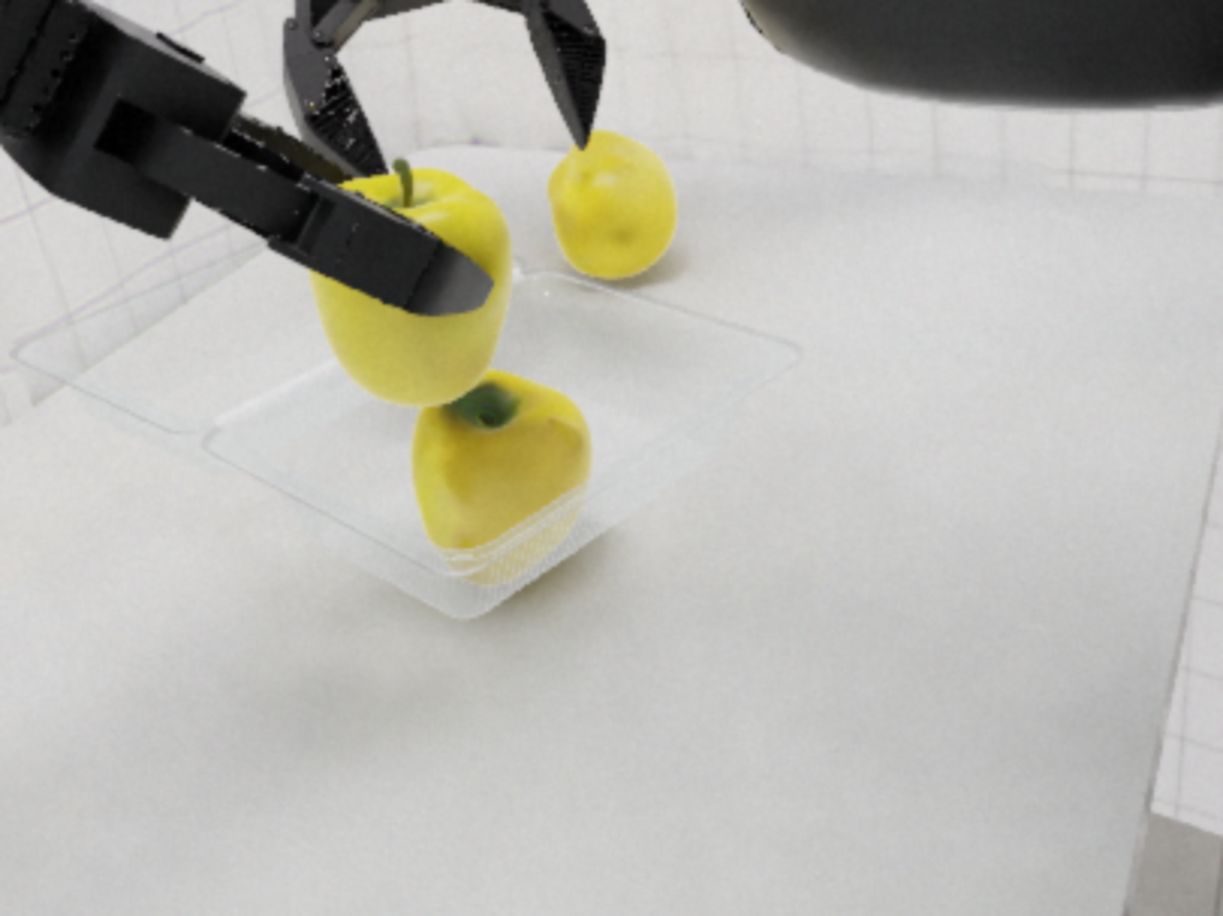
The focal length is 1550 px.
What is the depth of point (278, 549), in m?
0.699
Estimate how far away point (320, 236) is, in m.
0.495
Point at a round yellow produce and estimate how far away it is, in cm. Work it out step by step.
Position in the image: (606, 206)
Edge pixels: (611, 132), (611, 276)
Apparent size = 276 - 132 = 144 px
Physical size: about 8.6 cm
Distance = focal length * physical size / apparent size = 1550 * 8.6 / 144 = 92.6 cm
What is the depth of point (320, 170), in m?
0.601
